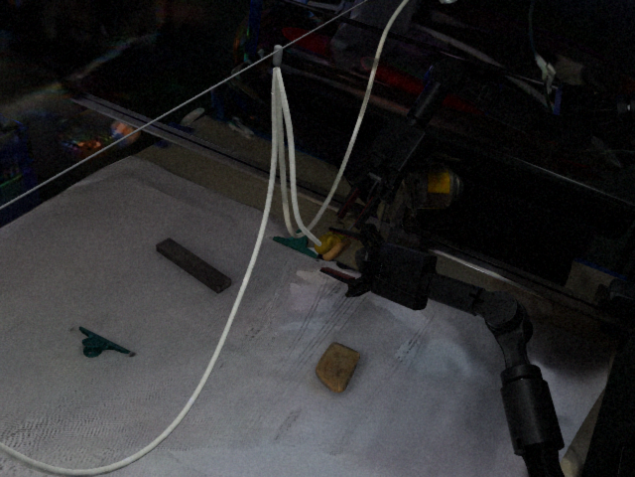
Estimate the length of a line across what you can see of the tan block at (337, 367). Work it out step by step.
True size ≈ 8.5 cm
Opposite edges: (319, 358), (353, 375)
Size in pixels = √((353 - 319)² + (375 - 358)²) = 38 px
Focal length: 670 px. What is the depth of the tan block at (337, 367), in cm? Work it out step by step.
Distance = focal length × true size / size in pixels = 670 × 8.5 / 38 = 149.9 cm
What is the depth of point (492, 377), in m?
1.543
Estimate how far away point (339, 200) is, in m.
2.050
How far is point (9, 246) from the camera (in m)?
1.706
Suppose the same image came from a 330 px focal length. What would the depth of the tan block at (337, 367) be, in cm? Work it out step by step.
Distance = focal length × true size / size in pixels = 330 × 8.5 / 38 = 73.8 cm
